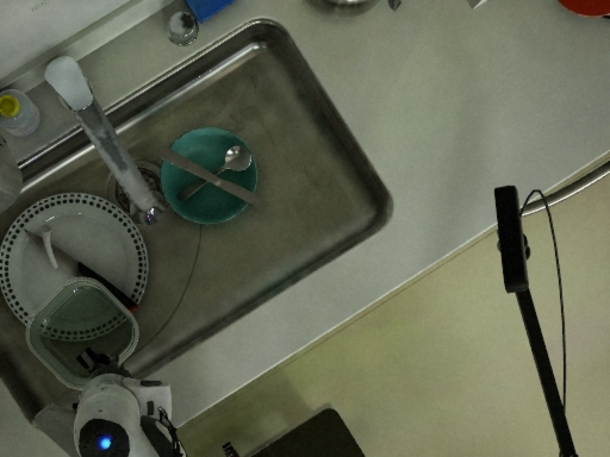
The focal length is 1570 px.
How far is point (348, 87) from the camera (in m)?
2.704
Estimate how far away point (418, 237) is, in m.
2.703
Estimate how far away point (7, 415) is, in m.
2.648
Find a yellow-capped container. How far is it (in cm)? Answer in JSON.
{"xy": [26, 121], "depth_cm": 253.0}
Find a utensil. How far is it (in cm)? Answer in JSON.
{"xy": [235, 155], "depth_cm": 277.5}
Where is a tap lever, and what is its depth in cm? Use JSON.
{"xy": [74, 85], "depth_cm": 247.1}
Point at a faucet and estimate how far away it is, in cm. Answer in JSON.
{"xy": [105, 141], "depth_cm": 255.5}
